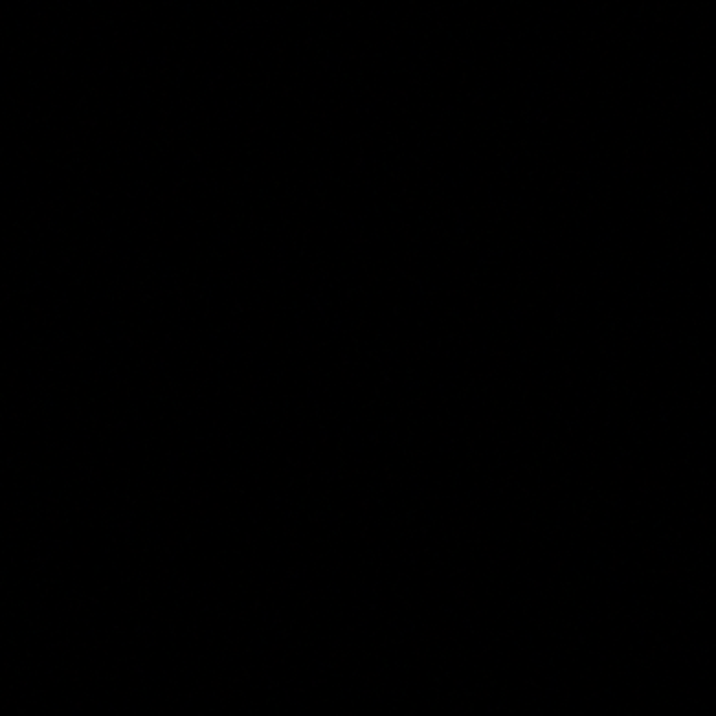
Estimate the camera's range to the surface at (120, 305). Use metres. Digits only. 2.28
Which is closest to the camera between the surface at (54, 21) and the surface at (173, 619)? surface at (54, 21)
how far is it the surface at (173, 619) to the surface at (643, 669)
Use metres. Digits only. 0.86
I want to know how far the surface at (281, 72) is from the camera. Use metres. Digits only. 2.05
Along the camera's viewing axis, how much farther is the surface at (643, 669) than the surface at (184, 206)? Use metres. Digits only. 0.44
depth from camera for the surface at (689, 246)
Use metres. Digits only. 2.17
